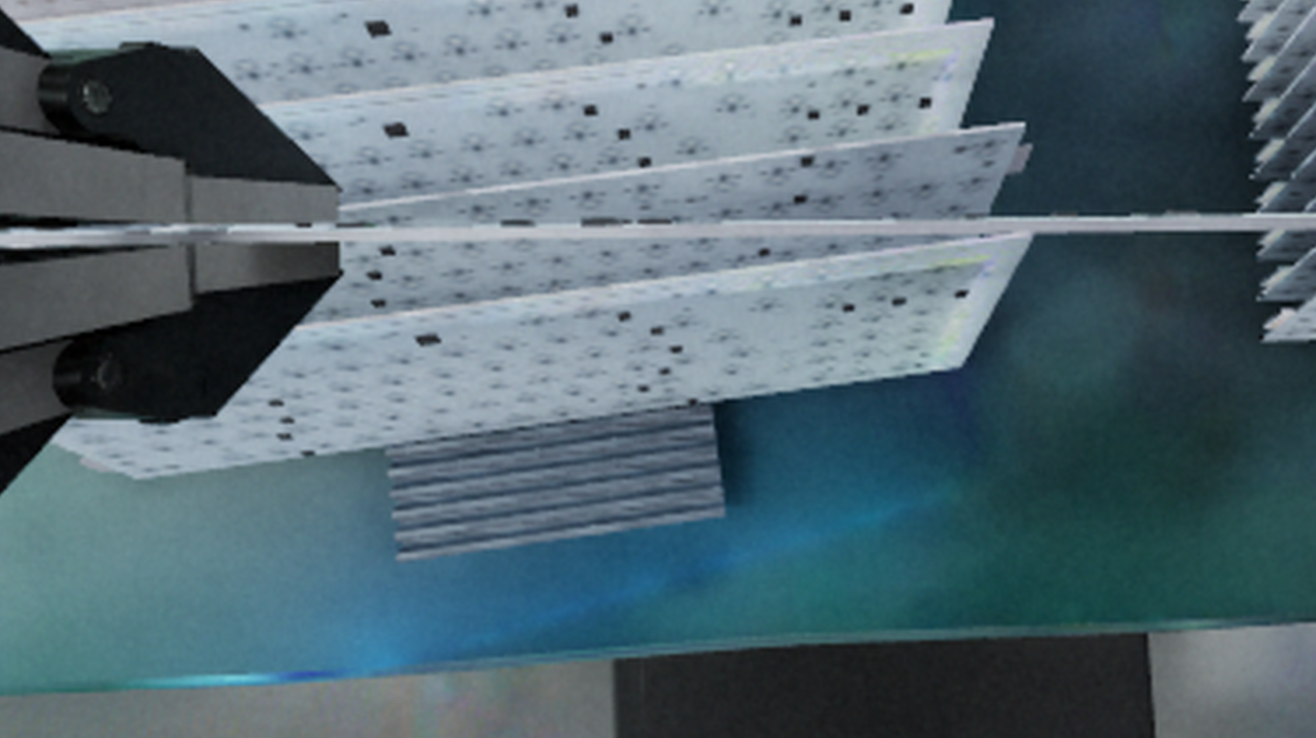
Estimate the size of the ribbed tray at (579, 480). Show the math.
Physical size ≈ 14.4 cm
Opposite edges: (399, 503), (716, 459)
Size in the image = sqrt((716 - 399)^2 + (503 - 459)^2) = 320 px
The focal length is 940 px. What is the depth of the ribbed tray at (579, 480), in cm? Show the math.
Distance = focal length * physical size / size in the image = 940 * 14.4 / 320 = 42.3 cm
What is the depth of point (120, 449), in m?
0.381
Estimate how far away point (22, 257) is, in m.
0.098
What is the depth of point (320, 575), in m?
0.433
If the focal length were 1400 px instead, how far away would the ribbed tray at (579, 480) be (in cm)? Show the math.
Distance = focal length * physical size / size in the image = 1400 * 14.4 / 320 = 63.0 cm
